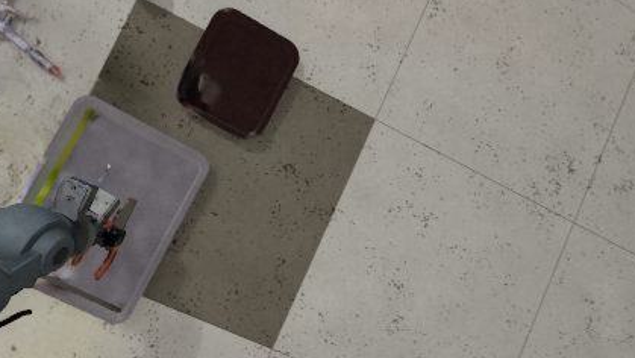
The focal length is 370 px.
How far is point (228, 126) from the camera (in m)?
0.797
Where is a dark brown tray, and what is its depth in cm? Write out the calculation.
Location: (250, 72)
Edges: (211, 122), (263, 26)
Apparent span = sqrt((263 - 211)^2 + (122 - 26)^2) = 109 px
Physical span: about 24.5 cm
Distance = focal length * physical span / apparent span = 370 * 24.5 / 109 = 83.2 cm
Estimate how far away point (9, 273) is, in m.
0.421
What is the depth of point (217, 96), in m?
0.815
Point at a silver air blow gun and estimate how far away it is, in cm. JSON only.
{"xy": [44, 64], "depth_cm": 76.2}
